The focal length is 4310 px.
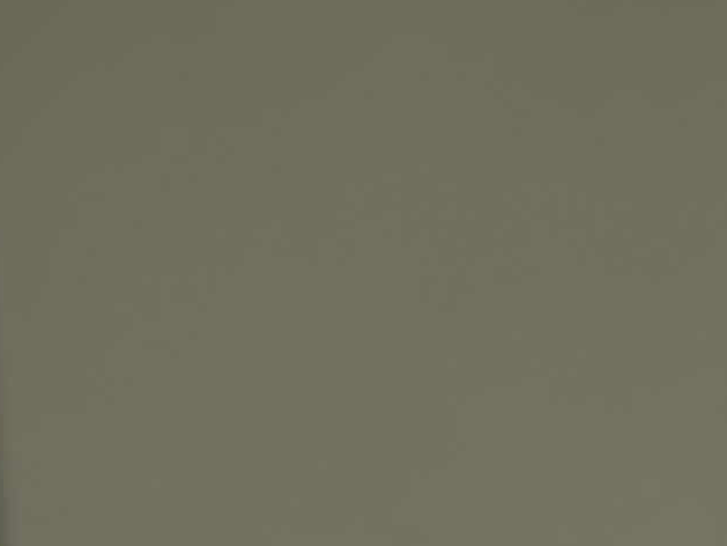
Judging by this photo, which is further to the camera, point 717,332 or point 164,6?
point 164,6

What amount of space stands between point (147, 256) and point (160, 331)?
0.109 feet

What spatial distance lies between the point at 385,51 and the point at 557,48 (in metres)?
0.063

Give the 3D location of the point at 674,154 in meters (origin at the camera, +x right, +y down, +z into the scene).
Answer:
(0.112, -0.043, 1.548)

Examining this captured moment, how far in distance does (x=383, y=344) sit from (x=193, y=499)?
0.089 meters

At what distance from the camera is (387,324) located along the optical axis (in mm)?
1517

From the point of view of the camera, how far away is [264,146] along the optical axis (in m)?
1.566

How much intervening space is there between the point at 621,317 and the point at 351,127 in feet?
0.426

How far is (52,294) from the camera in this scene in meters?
1.537

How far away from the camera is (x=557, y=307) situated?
1.515 meters

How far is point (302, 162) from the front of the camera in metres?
1.560

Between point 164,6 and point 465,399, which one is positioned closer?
point 465,399

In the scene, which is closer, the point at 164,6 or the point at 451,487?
the point at 451,487

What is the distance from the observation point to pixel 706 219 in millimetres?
1530

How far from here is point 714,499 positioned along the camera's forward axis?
1465 mm

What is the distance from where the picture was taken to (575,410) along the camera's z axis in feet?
4.888

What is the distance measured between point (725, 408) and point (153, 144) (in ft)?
0.782

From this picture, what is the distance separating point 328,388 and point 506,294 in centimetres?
7.2

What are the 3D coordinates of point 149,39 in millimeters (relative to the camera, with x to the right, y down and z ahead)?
(-79, -86, 1598)

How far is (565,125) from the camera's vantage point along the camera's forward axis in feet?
5.115

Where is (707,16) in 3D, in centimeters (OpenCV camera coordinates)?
(12.7, -9.4, 158.1)
